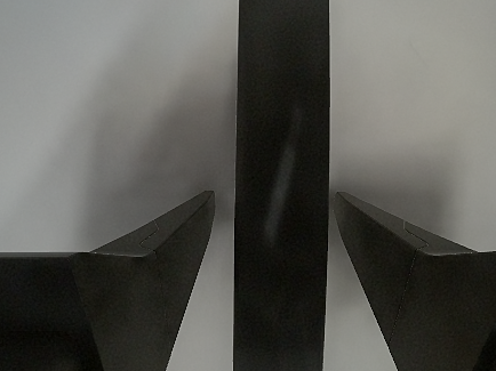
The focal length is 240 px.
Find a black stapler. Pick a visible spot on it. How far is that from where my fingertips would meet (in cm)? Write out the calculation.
Where the fingertips would meet: pixel (275, 202), depth: about 11.2 cm
Black stapler: pixel (293, 258), depth: about 7.2 cm
Ahead = object depth - fingertip depth = 7.2 - 11.2 = -4.0 cm
Right of the fingertips: about 0.5 cm
Down from the fingertips: about 1.0 cm
Straight-line distance = sqrt(ahead^2 + right^2 + down^2) = sqrt((-4.0)^2 + 0.5^2 + 1.0^2) = 4.2 cm
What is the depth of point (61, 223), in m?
0.117
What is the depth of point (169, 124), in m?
0.124
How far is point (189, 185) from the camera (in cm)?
12.1
